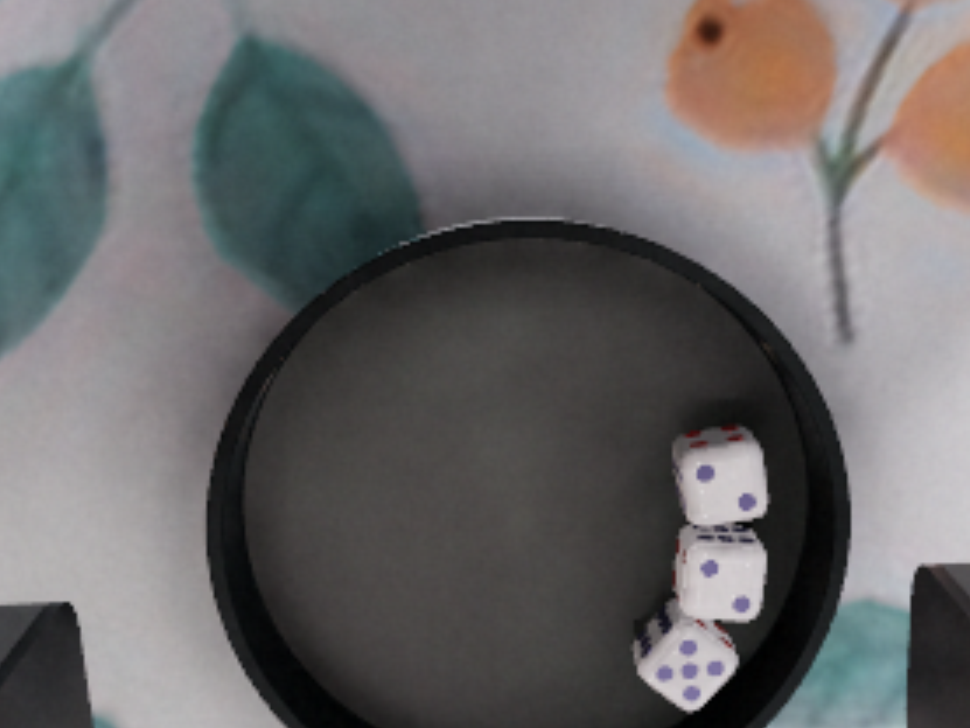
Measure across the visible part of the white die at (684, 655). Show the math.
True span ≈ 1.3 cm
Opposite edges: (648, 625), (720, 685)
Span in pixels = sqrt((720 - 648)^2 + (685 - 625)^2) = 94 px
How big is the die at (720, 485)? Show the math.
True span ≈ 1.3 cm
Opposite edges: (714, 427), (725, 521)
Span in pixels = sqrt((725 - 714)^2 + (521 - 427)^2) = 95 px
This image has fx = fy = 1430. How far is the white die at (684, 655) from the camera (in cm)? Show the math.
Depth = focal length * true span / span in pixels = 1430 * 1.3 / 94 = 19.8 cm
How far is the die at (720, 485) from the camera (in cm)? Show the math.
Depth = focal length * true span / span in pixels = 1430 * 1.3 / 95 = 19.6 cm
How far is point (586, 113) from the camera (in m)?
0.185
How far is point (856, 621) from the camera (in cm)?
20.7
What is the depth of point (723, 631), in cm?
19.9
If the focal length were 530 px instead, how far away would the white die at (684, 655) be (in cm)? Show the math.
Depth = focal length * true span / span in pixels = 530 * 1.3 / 94 = 7.3 cm
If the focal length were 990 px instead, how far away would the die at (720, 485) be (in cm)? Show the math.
Depth = focal length * true span / span in pixels = 990 * 1.3 / 95 = 13.5 cm
